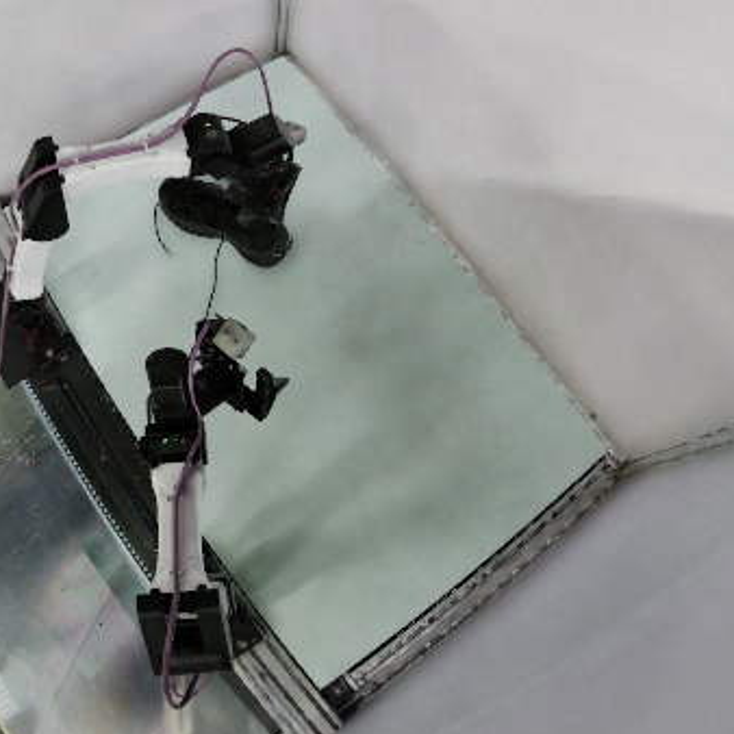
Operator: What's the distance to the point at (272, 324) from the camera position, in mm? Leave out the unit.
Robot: 1294
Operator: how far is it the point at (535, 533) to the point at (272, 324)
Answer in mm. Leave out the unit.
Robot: 628
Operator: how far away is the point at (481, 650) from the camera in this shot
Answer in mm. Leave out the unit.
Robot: 1016
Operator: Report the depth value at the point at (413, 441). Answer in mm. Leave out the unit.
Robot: 1270
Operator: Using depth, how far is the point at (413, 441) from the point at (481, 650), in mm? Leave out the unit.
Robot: 404
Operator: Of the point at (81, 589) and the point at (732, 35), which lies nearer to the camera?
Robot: point at (732, 35)
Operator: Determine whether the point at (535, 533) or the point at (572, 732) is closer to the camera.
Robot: point at (572, 732)
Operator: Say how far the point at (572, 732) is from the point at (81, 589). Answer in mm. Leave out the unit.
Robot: 856
